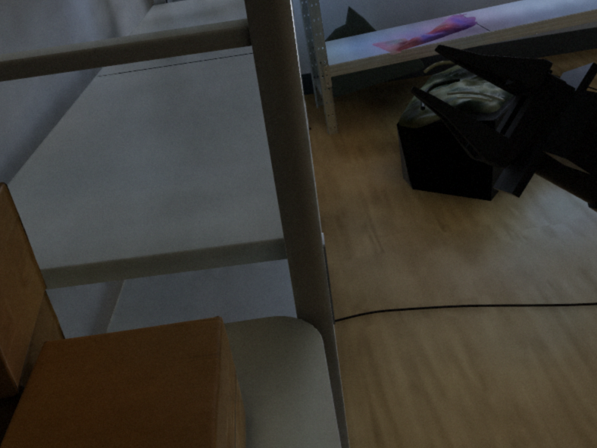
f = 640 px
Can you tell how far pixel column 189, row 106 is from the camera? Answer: 1004 millimeters
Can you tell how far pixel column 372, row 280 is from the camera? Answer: 1898 millimeters
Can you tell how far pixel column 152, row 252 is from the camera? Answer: 630 millimeters
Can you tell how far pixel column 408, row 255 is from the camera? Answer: 1986 millimeters
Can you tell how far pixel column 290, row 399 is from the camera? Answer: 517 millimeters
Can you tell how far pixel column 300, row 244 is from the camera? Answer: 567 millimeters
